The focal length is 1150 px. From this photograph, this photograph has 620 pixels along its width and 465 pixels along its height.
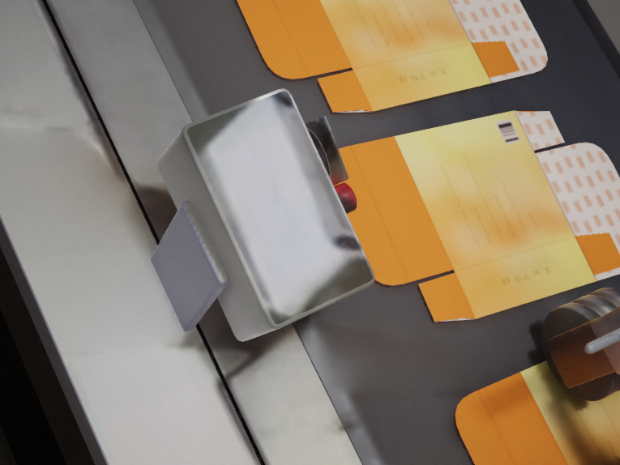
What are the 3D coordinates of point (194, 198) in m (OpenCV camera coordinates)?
(-0.054, -0.016, 0.543)

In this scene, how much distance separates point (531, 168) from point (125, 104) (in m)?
0.255

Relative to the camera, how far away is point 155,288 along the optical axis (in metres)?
0.603

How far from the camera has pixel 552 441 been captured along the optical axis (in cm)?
64.4

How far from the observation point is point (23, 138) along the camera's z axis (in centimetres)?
61.3

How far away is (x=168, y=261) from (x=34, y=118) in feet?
0.369

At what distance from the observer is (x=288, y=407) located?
0.601 m

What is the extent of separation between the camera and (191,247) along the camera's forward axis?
1.827 feet

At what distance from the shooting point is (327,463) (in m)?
0.595

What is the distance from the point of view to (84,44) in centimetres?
64.9

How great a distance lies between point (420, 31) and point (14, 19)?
25.3 centimetres

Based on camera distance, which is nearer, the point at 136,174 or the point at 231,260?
the point at 231,260

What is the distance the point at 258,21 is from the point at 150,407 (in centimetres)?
25.0

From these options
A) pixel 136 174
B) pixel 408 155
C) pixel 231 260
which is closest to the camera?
pixel 231 260

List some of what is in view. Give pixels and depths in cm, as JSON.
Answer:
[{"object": "silver metal box", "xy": [263, 177], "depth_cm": 52.9}]

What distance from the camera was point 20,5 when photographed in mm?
646

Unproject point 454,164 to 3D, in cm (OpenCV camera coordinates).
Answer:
(8.8, -4.2, 70.0)

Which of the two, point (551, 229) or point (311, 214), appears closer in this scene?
point (311, 214)
